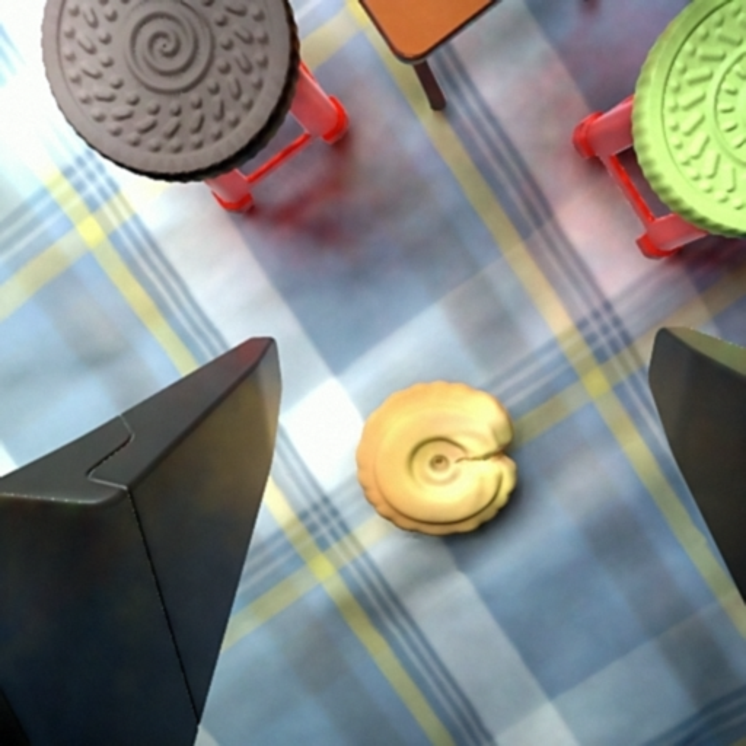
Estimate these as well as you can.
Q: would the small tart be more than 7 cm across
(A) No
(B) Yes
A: A
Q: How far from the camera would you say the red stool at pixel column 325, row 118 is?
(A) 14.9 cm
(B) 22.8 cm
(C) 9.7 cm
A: A
